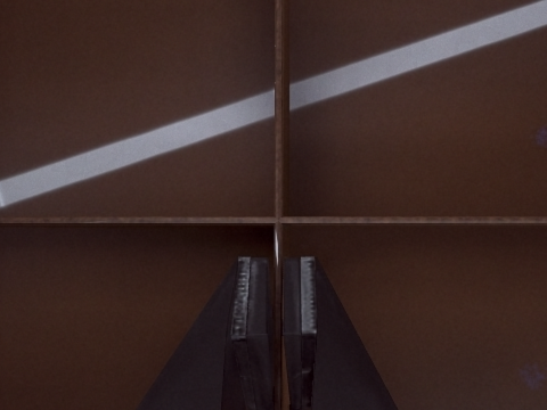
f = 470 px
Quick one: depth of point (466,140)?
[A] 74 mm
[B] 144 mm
B
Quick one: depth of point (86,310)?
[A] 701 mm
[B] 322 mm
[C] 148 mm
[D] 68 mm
C
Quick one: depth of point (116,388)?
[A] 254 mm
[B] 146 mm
B
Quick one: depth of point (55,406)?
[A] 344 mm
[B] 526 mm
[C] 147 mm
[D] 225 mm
C
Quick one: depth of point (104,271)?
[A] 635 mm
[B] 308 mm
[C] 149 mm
C
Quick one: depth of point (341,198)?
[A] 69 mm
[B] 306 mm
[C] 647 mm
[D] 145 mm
D
